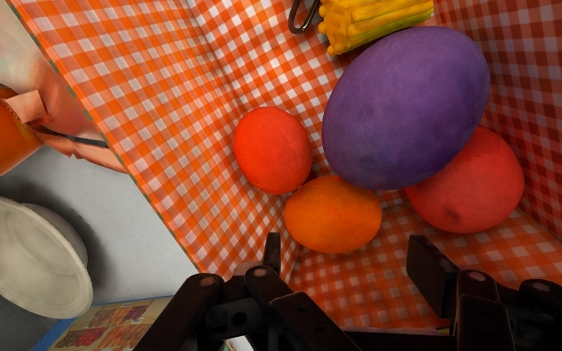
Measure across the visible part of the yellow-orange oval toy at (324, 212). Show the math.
True span ≈ 5.5 cm
Edge pixels: (289, 197), (375, 234)
Span in the image = √((375 - 289)² + (234 - 197)²) = 94 px
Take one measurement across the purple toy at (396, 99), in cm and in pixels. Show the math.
True span ≈ 6.2 cm
Edge pixels: (355, 58), (454, 157)
Span in the image = √((454 - 355)² + (157 - 58)²) = 140 px
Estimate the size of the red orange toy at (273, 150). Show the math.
True span ≈ 5.1 cm
Edge pixels: (252, 109), (293, 190)
Span in the image = √((293 - 252)² + (190 - 109)²) = 91 px
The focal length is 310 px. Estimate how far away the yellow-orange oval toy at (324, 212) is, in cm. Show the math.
Depth = focal length × true span / span in the image = 310 × 5.5 / 94 = 18.1 cm
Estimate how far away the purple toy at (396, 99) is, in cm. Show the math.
Depth = focal length × true span / span in the image = 310 × 6.2 / 140 = 13.7 cm
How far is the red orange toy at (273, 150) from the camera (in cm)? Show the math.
Depth = focal length × true span / span in the image = 310 × 5.1 / 91 = 17.4 cm
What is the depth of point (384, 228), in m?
0.21
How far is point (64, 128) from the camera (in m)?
0.25
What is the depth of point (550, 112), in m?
0.12
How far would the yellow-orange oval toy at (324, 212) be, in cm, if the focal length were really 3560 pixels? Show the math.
Depth = focal length × true span / span in the image = 3560 × 5.5 / 94 = 208.3 cm
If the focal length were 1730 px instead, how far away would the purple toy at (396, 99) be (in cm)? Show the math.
Depth = focal length × true span / span in the image = 1730 × 6.2 / 140 = 76.6 cm
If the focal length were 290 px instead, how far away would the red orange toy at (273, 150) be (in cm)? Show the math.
Depth = focal length × true span / span in the image = 290 × 5.1 / 91 = 16.3 cm
